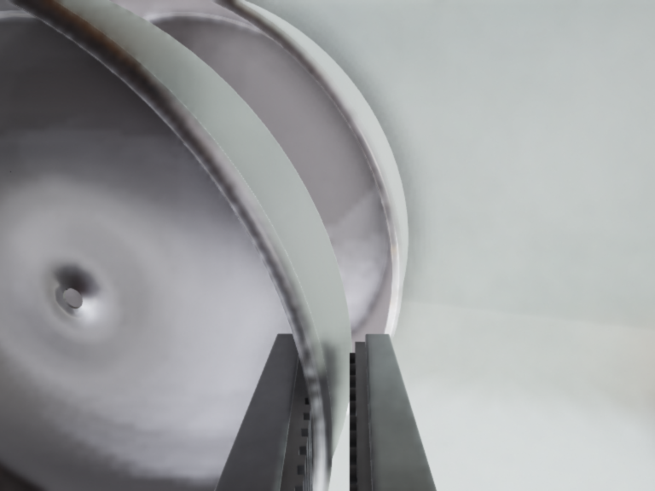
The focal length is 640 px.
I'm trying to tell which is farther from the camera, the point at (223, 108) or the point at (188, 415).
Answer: the point at (188, 415)
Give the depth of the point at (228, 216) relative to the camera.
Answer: 14.0 centimetres
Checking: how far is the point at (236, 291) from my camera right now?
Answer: 14.6 centimetres
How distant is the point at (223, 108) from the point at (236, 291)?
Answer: 4.9 centimetres
